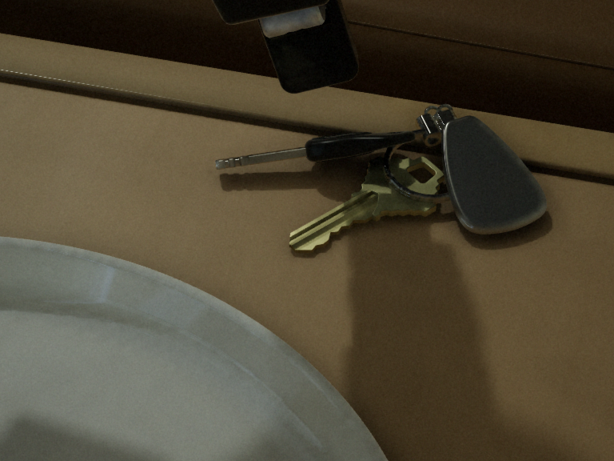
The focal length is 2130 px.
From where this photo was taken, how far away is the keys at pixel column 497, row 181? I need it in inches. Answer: roughly 24.3 inches
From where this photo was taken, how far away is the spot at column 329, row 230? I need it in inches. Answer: roughly 24.1 inches
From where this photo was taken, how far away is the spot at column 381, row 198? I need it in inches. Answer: roughly 24.3 inches
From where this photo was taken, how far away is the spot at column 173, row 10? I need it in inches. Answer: roughly 30.0 inches
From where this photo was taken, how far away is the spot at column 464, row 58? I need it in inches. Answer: roughly 29.1 inches
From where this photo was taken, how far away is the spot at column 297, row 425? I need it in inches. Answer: roughly 21.6 inches
